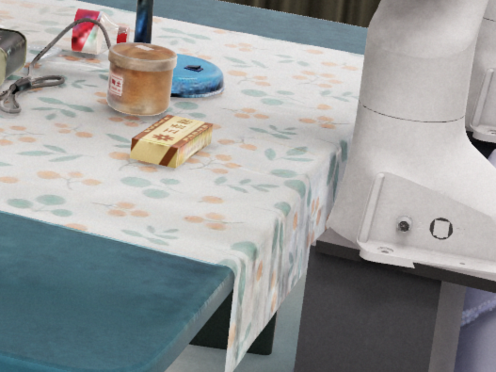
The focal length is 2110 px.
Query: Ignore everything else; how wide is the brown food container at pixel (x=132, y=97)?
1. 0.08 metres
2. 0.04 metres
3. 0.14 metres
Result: 1
